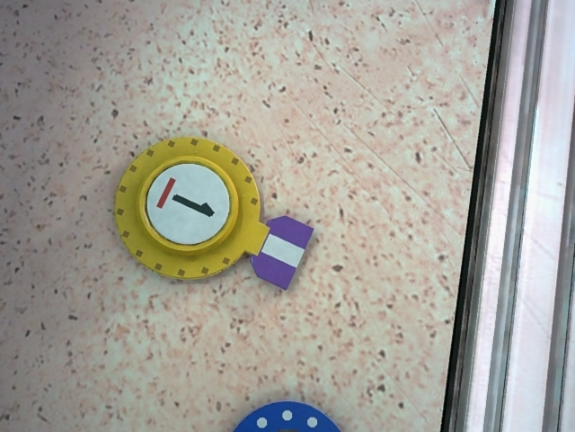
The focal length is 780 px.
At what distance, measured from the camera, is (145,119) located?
1.305ft

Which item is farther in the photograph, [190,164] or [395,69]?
[395,69]

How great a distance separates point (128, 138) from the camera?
395 millimetres

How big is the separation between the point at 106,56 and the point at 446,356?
0.23 metres

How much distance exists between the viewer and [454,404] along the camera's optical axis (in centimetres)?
40.9

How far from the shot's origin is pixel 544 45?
0.43 meters

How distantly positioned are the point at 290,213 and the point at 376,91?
0.08 m

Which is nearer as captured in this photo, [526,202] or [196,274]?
[196,274]

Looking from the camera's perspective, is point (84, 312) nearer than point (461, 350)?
Yes

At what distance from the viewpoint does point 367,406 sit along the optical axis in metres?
0.38

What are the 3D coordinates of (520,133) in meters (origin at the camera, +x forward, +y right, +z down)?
(0.429, 0.129, -0.045)

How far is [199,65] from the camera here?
0.41 m

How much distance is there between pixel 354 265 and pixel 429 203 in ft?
0.17

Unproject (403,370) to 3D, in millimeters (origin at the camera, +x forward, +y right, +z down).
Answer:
(389, 58, 77)

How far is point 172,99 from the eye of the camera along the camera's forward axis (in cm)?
40.1

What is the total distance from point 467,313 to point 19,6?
0.29 meters

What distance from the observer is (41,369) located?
0.37 m

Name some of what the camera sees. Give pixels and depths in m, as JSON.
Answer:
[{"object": "gold medal", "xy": [266, 247], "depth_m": 0.387}]
